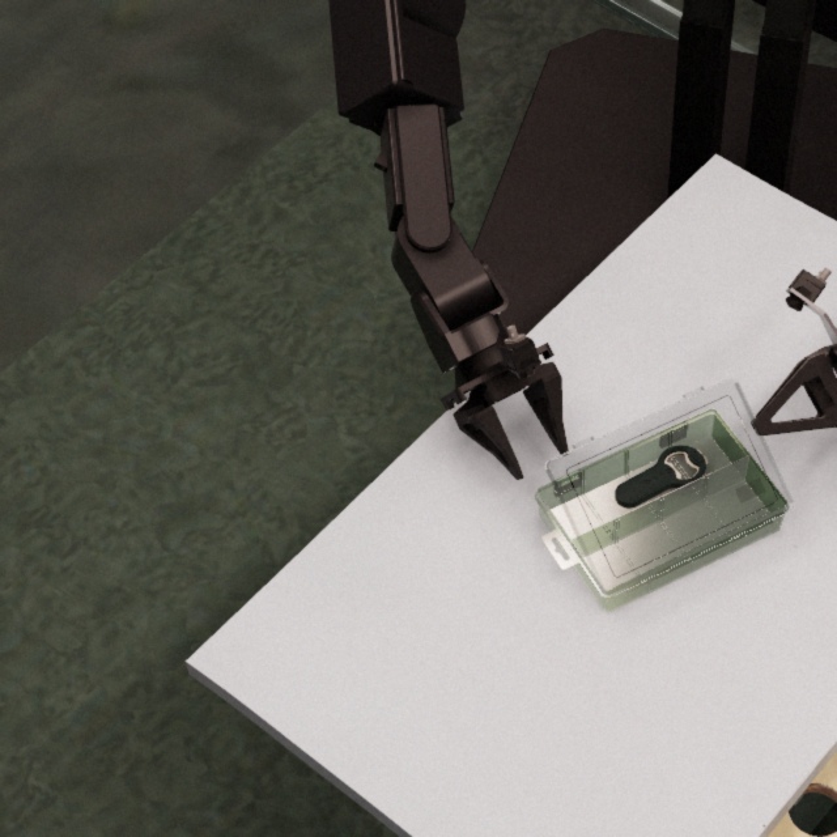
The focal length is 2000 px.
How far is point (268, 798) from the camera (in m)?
2.411
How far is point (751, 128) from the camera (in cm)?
242.0
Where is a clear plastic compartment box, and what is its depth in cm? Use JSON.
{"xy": [620, 540], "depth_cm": 177.4}
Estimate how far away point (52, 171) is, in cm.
305.9
